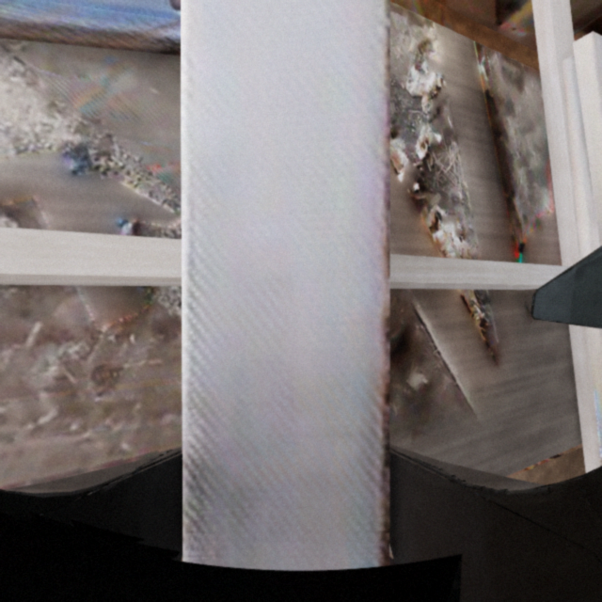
### Range to the spot at column 265, row 179?
10cm

### Estimate the distance from the camera to the pale wood plank at column 81, row 258.
22cm

### Estimate the distance that separates the pale wood plank at column 81, row 258 and the spot at column 476, row 509.
23cm

### What depth would a depth sensor at the camera report for the spot at column 476, row 509?
6cm

### Please compute the straight-line distance between the spot at column 182, row 256 and the spot at column 173, row 240.
16cm

### For the spot at column 366, row 359 and the spot at column 567, row 515, which is farther from the camera?
The spot at column 366, row 359

### As seen in the photo, which lies farther from the camera: the spot at column 173, row 240 or the spot at column 182, row 256?
The spot at column 173, row 240

